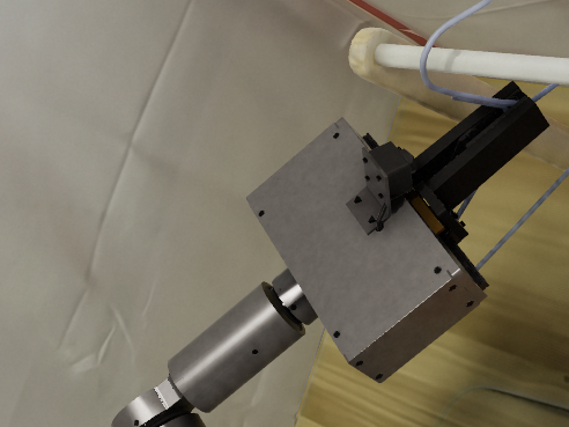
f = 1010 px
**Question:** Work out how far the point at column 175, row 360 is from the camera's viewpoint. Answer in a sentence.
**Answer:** It's roughly 63.8 centimeters from the lens.

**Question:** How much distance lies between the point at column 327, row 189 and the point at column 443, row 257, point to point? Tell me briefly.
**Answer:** Somewhere around 9.5 centimeters.

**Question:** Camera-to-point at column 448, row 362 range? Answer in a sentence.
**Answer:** I'd estimate 102.2 centimeters.

